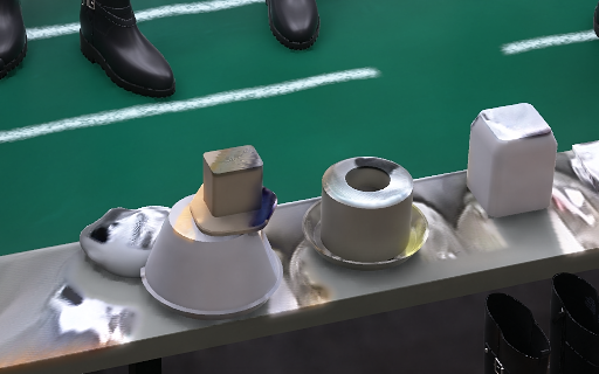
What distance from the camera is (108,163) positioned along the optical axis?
3.453 metres

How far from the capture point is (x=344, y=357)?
422.7cm

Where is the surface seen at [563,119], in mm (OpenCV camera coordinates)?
(440, -112, 3591)

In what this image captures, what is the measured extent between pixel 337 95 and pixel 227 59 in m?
0.218

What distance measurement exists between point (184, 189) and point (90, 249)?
260 mm

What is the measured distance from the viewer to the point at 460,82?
3679 millimetres

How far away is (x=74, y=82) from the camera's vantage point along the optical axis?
3.648m

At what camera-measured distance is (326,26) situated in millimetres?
3822

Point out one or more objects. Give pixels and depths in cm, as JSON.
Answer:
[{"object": "silver-grey pot", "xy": [355, 208], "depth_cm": 315.1}, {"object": "black boot", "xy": [104, 30], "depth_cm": 363.8}, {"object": "white container", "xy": [522, 182], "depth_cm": 328.7}, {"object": "box-shaped block", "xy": [232, 199], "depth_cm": 307.2}]

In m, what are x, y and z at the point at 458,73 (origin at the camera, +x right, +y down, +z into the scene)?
(0.273, -0.196, 3.704)

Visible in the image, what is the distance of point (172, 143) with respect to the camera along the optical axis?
3.504m

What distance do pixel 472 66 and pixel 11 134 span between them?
80.7 cm

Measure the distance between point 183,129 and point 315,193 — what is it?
0.279 meters

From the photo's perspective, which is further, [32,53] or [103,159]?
[32,53]

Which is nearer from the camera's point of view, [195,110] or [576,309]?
[576,309]

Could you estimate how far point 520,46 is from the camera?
378.2cm

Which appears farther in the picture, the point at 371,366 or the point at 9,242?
the point at 371,366

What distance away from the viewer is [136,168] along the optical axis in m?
3.441
